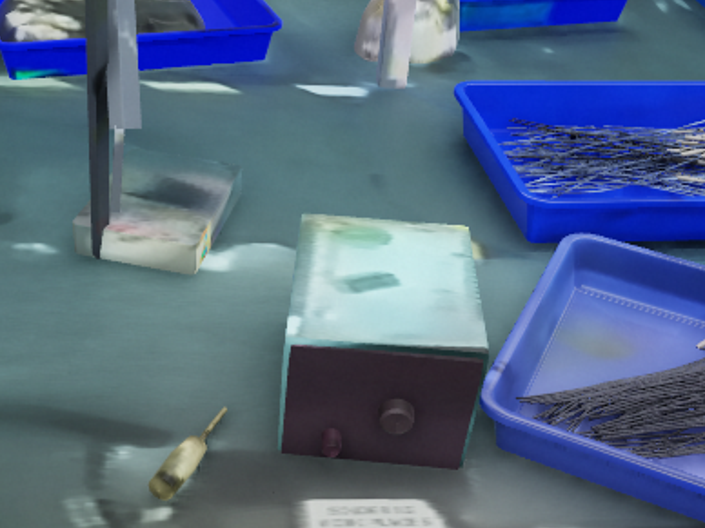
[INFO] the surface at (567, 19) ↔ the thin wires @ (658, 180) distance (inches): 19.1
[INFO] the beige screwdriver @ (175, 476) depth (inches): 25.6
[INFO] the thin wires @ (658, 180) range from camera (inches): 41.8
[INFO] farthest of the surface at (446, 207) and the teal soldering station @ (369, 352): surface at (446, 207)
[INFO] distance from camera to the surface at (413, 316) (inches): 26.8
